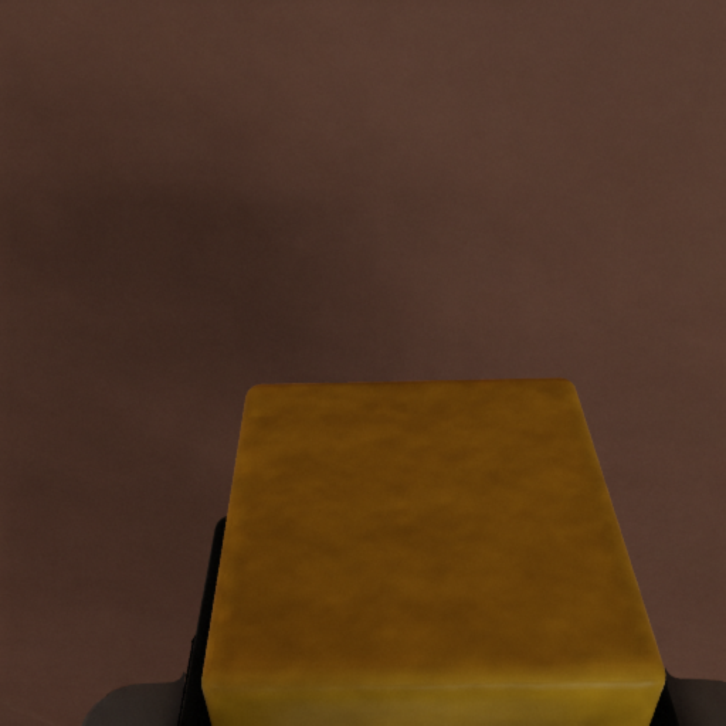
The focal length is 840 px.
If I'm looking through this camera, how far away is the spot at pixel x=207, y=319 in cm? 24.9 cm
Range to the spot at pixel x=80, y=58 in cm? 20.1 cm
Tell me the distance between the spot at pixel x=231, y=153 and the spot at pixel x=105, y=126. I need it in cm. 3.2 cm
